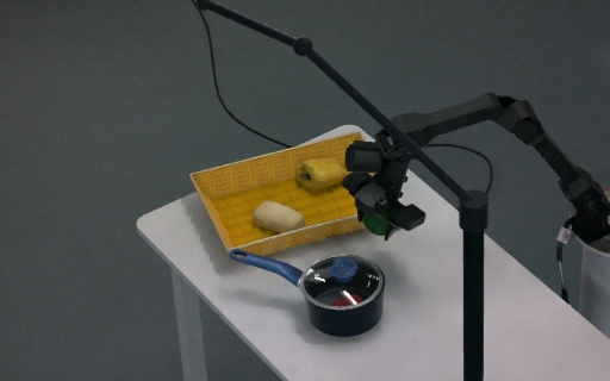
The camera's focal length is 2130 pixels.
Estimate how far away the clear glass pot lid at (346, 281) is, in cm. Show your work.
Actual span ≈ 17.1 cm
Endpoints: (300, 281), (383, 281)
Span in the image = 383 − 300 = 83 px
Distance = focal length × actual span ÷ span in the image = 2130 × 17.1 ÷ 83 = 438.8 cm
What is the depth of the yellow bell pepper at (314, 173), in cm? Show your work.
Actual span ≈ 10.1 cm
Endpoints: (297, 180), (340, 165)
Span in the image = √((340 − 297)² + (180 − 165)²) = 46 px
Distance = focal length × actual span ÷ span in the image = 2130 × 10.1 ÷ 46 = 467.7 cm
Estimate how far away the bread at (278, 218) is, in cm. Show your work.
Actual span ≈ 5.9 cm
Endpoints: (275, 230), (283, 205)
Span in the image = √((283 − 275)² + (230 − 205)²) = 26 px
Distance = focal length × actual span ÷ span in the image = 2130 × 5.9 ÷ 26 = 483.3 cm
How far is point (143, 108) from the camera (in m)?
6.29
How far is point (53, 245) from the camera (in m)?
5.83
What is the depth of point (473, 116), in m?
4.33
